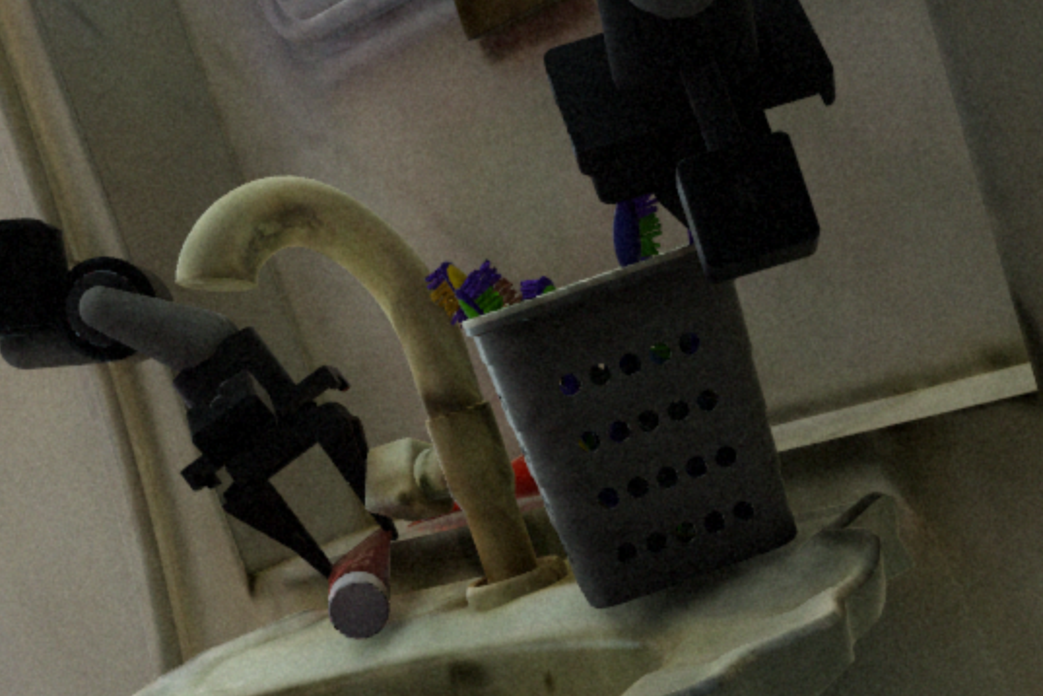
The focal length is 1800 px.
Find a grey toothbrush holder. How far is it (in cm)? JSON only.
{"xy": [525, 376], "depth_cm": 73.3}
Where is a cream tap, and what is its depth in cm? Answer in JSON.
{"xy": [373, 259], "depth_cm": 86.2}
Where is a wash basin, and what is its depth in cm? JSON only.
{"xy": [523, 675], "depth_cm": 85.6}
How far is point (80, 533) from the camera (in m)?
1.242
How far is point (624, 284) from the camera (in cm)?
72.8
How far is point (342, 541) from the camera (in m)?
1.166
